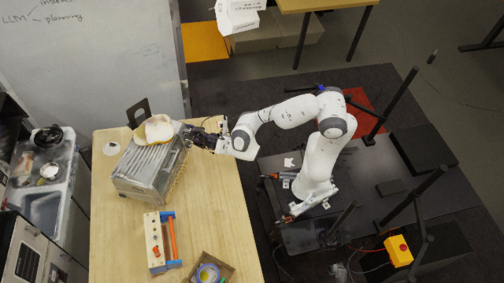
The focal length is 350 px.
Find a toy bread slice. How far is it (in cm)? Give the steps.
Pixel: (161, 132)
Edges: (145, 134), (173, 130)
Size in pixels = sqrt((173 - 145)**2 + (134 - 130)**2) = 28 px
Real size ~ 13.1 cm
Depth = focal length * real size / size in pixels = 350 * 13.1 / 28 = 163.8 cm
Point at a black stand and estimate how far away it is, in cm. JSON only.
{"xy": [142, 104], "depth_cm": 163.5}
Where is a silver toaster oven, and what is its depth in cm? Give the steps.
Pixel: (154, 162)
Edges: (126, 147), (178, 172)
Size in pixels = sqrt((178 - 126)**2 + (172 - 147)**2) = 58 px
Real size ~ 28.3 cm
Depth = focal length * real size / size in pixels = 350 * 28.3 / 58 = 170.8 cm
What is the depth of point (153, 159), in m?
1.625
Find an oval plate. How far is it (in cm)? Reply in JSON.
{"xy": [161, 118], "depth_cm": 173.5}
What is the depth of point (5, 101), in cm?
163.3
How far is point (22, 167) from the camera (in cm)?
176.0
